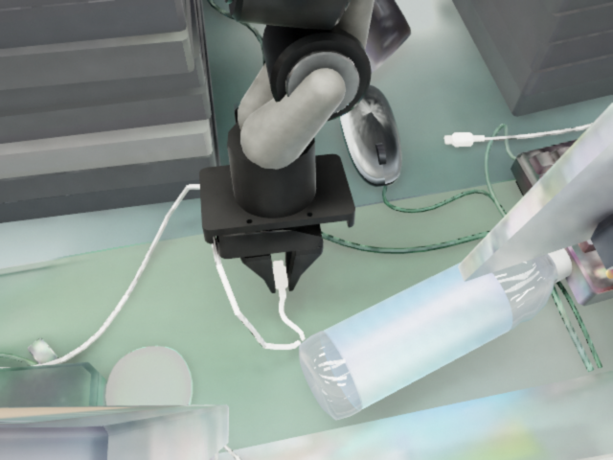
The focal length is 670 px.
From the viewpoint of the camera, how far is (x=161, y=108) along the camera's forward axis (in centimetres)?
48.3

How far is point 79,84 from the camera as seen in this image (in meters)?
0.456

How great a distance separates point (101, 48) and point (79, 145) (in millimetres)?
97

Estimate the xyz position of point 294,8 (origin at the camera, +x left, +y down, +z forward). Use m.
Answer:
(0.006, -0.112, 0.337)

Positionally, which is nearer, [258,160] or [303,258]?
[258,160]

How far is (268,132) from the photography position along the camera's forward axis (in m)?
0.388

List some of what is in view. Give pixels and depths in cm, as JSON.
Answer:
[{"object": "white cable plug", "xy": [464, 139], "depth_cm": 59.8}, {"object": "green cable", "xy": [397, 251], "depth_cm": 54.8}, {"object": "clear bottle", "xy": [383, 362], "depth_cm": 45.0}, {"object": "computer mouse", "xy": [373, 158], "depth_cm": 57.1}]

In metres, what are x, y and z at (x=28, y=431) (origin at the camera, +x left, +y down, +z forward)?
(0.051, 0.037, 0.123)

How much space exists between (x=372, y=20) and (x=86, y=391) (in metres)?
0.394

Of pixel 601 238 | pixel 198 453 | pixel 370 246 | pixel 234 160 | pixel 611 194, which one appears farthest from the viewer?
pixel 370 246

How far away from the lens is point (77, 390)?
0.466 metres

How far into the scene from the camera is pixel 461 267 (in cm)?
41.5

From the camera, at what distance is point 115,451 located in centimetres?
13.1

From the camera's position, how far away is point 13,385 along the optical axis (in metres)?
0.467

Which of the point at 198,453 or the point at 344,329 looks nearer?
the point at 198,453

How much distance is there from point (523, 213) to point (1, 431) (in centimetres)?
25.4

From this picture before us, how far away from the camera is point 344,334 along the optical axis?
459mm

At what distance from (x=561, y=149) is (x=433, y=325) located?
0.197 m
